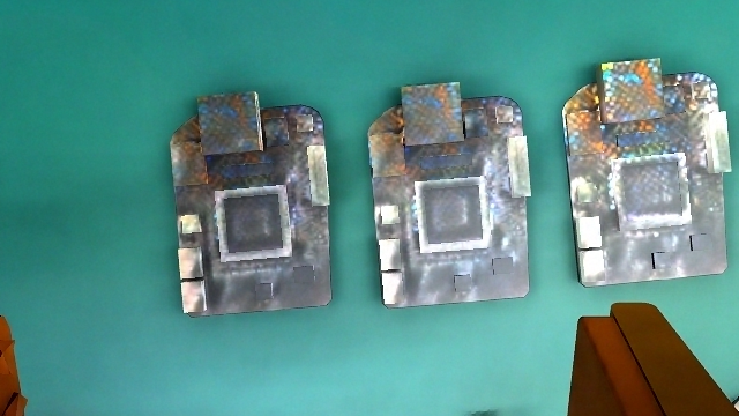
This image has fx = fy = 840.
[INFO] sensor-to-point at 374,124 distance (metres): 0.214
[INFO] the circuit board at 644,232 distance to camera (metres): 0.214
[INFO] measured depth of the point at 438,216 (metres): 0.212
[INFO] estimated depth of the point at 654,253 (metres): 0.212
